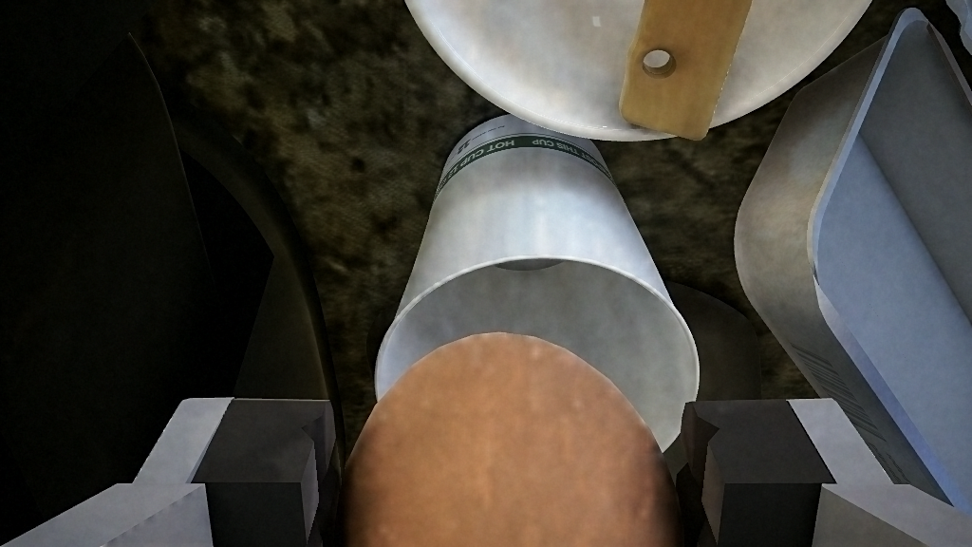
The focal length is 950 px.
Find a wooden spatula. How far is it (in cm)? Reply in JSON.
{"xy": [706, 38], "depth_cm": 24.0}
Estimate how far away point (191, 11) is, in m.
0.308
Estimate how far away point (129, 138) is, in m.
0.237
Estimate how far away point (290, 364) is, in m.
0.305
